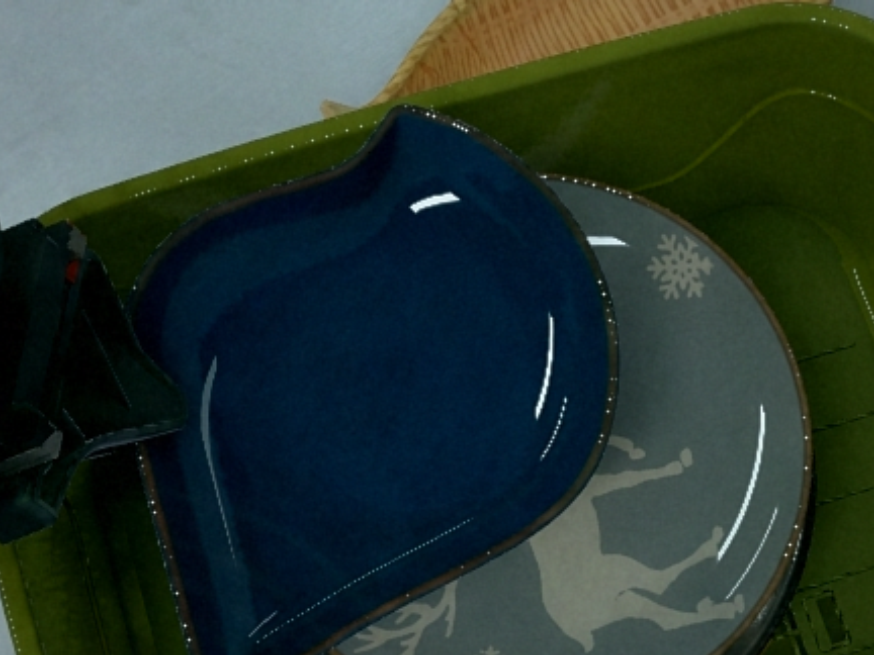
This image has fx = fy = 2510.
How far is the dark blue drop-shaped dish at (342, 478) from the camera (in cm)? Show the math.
Real span ≈ 17.5 cm
Edges: (147, 497), (594, 252)
Span in the image = √((594 - 147)² + (497 - 252)²) = 510 px
Distance = focal length · real span / span in the image = 2510 · 17.5 / 510 = 86.1 cm
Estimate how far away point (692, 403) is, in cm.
97.7
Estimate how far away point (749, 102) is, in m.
1.001
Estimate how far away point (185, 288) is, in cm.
85.3
